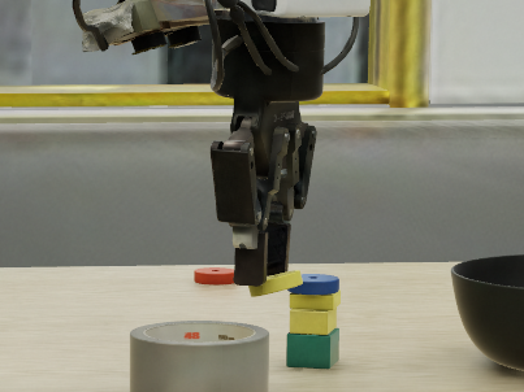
4 centimetres: is the green block at (297, 352) wider than that? Answer yes or no. No
I'd like the distance from the camera to the blue ring at (328, 286). Give it in centimetres. Round it. Write numbers in words. Two hundred three centimetres
